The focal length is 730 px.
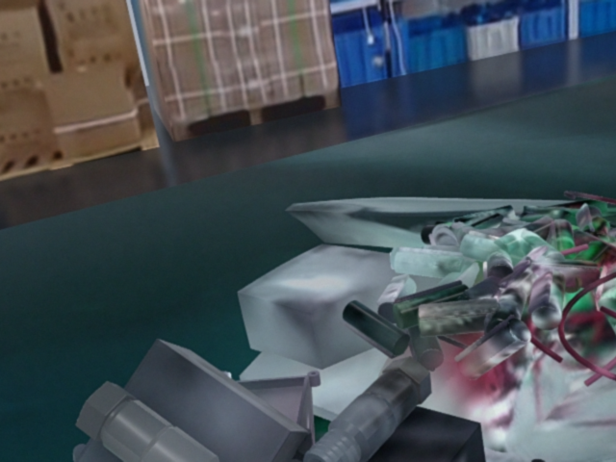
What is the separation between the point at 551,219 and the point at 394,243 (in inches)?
9.50

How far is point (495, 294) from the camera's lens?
0.46 meters

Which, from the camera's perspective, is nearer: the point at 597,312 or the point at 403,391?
the point at 403,391

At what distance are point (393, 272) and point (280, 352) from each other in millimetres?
109

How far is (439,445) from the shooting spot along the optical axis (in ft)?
1.30

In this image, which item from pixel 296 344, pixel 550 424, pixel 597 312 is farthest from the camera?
pixel 296 344

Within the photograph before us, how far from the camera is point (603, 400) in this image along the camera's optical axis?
0.48 meters

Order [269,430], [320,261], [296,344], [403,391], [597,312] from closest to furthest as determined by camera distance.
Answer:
1. [269,430]
2. [403,391]
3. [597,312]
4. [296,344]
5. [320,261]

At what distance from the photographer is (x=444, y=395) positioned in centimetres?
48.3

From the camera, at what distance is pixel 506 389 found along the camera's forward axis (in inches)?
18.38

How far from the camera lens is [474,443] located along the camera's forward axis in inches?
15.80

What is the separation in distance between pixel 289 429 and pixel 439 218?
1.101ft

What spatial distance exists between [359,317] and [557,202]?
25.3cm

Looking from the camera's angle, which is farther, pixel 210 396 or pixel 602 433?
pixel 602 433

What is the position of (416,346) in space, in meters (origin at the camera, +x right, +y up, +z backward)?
(0.070, -0.075, -0.468)

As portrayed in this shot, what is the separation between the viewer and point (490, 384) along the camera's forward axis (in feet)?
1.52

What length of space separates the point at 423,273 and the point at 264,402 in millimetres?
179

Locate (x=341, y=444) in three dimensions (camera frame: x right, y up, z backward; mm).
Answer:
(17, -107, -364)

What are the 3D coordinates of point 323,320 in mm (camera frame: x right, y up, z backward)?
(12, -67, -544)

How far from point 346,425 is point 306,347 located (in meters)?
0.18

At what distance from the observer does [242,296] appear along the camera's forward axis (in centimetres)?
57.7

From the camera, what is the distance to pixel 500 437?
1.508 feet

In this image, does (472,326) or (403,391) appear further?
(472,326)
